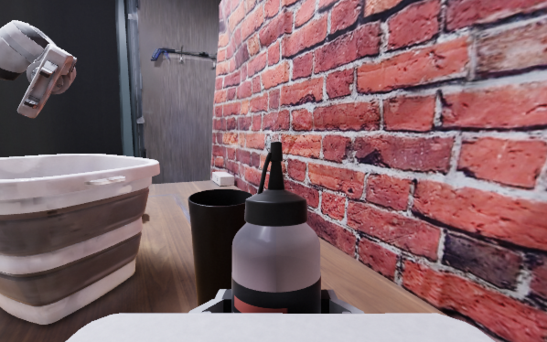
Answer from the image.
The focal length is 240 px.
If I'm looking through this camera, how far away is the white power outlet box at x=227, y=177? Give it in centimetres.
110.7 centimetres
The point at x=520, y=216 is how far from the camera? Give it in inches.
11.0 inches
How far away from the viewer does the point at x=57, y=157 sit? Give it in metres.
0.441 metres
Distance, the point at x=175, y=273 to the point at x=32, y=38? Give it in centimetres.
76.2 centimetres
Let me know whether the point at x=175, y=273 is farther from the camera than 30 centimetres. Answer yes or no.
yes
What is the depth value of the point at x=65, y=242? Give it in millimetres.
295 millimetres
